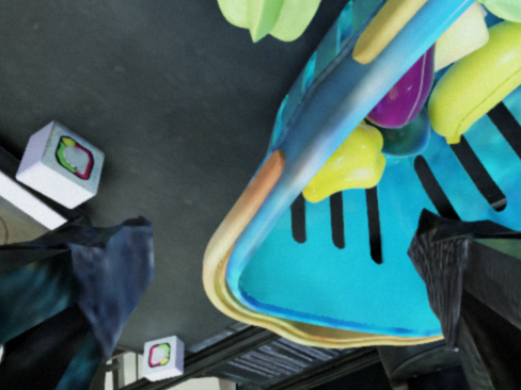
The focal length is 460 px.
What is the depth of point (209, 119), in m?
0.30
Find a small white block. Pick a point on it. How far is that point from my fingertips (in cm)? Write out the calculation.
Where the fingertips would meet: pixel (285, 229), depth ≈ 10.8 cm
Small white block: pixel (159, 360), depth ≈ 50.1 cm
Forward = object depth − fingertip depth = 50.1 − 10.8 = 39.3 cm
Right of the fingertips ≈ -16.7 cm
Down from the fingertips ≈ 17.0 cm
Total distance = √(forward² + right² + down²) = √(39.3² + (-16.7)² + 17.0²) = 46.0 cm
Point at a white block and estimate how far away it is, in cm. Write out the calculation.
Position in the image: (53, 168)
Opposite edges: (46, 196), (79, 136)
Apparent size = √((79 − 46)² + (196 − 136)²) = 68 px
Real size ≈ 4.2 cm
Distance = focal length × real size ÷ apparent size = 460 × 4.2 ÷ 68 = 28.4 cm
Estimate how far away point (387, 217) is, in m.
0.33
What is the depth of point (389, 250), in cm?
31.2
